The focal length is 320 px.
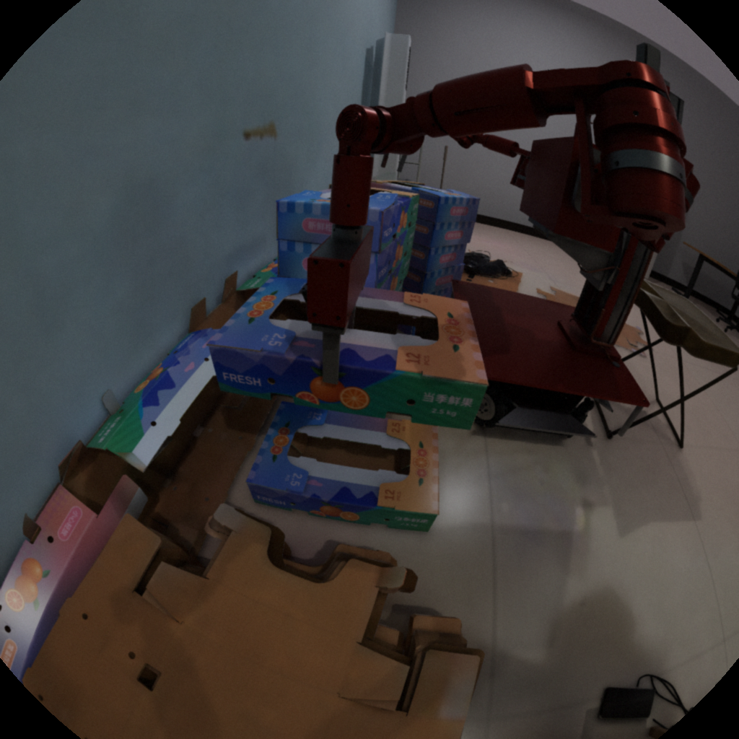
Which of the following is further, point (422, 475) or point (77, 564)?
point (422, 475)

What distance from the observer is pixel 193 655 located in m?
0.276

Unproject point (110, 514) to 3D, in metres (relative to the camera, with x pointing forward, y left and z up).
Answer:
(0.407, 0.465, -0.261)

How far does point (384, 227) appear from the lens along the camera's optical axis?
0.614 meters

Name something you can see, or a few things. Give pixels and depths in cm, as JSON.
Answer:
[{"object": "folding furniture", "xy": [666, 313], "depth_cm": 66.9}, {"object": "cardboard", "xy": [276, 676], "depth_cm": 28.1}, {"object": "stack box", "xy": [426, 229], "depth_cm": 99.4}]

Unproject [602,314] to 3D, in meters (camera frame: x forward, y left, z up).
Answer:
(0.710, -0.632, 0.150)

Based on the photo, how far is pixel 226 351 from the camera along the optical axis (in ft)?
1.413

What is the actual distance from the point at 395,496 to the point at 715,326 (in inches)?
49.21

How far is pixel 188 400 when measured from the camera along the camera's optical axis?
1.813 ft

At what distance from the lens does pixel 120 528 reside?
0.377 m

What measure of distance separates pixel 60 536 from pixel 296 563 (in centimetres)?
43.1

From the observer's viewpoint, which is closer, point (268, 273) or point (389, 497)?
point (389, 497)

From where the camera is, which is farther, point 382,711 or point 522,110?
point 382,711

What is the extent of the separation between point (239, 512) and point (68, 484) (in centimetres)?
34.2

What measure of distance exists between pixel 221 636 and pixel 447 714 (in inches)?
13.18

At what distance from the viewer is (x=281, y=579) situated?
1.310ft

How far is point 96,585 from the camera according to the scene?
0.294m

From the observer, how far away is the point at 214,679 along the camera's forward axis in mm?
256
